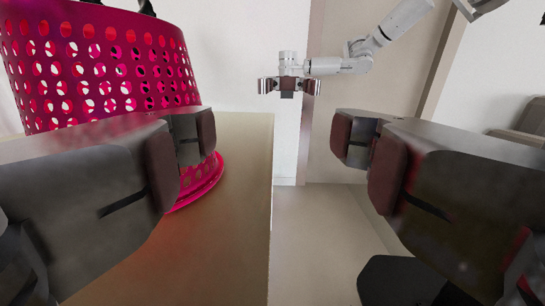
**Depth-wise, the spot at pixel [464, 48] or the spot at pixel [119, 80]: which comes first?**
spot at pixel [119, 80]

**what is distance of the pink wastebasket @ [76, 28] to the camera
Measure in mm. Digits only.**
182

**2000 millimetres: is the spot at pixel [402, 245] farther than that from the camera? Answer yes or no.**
no

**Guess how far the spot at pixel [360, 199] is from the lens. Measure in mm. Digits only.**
1506

